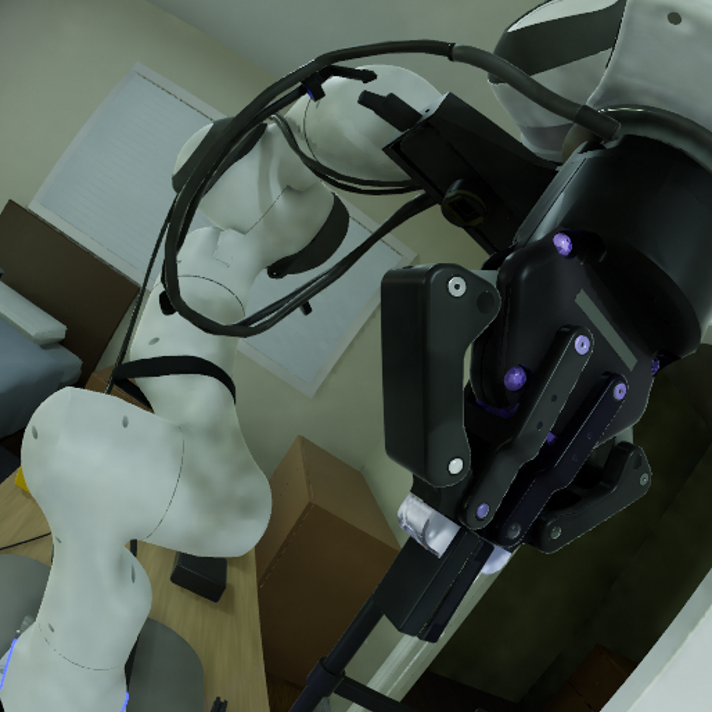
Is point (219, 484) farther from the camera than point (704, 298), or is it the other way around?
point (219, 484)
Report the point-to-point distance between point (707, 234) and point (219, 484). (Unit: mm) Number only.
409
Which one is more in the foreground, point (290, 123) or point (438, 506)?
point (438, 506)
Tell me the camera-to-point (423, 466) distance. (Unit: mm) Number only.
132
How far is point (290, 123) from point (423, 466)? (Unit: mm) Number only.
445
